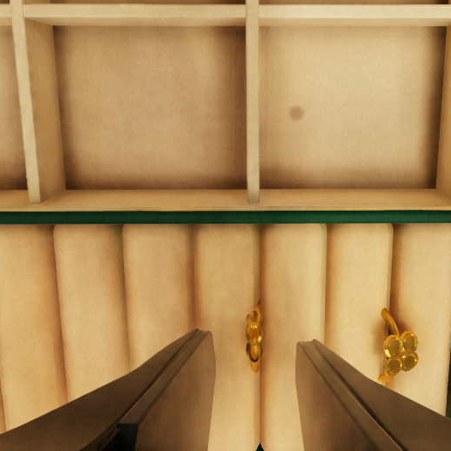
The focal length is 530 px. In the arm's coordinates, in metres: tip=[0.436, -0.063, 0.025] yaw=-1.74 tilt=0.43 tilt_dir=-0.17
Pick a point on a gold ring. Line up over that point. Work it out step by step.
Gold ring: pixel (256, 333)
Spot straight below the gripper: (252, 304)
Gap right in the image: about 0.001 m
Gap up in the image: about -0.006 m
Image right, in the arm's axes = (cos(yaw), sin(yaw)) = (cos(-1.74), sin(-1.74)) = (-0.168, -0.986)
Image up, in the arm's axes = (-sin(yaw), cos(yaw)) = (0.986, -0.168)
Move = gap right * image right + gap up * image up = 0.001 * (-0.168, -0.986) + (-0.006) * (0.986, -0.168) = (-0.006, 0.000) m
Goal = tip + move = (0.436, -0.063) + (-0.006, 0.000) = (0.430, -0.063) m
Distance to move = sqrt((-0.006)^2 + 0.000^2) = 0.006 m
Already lined up (within 0.02 m)? 0.006 < 0.02, so yes
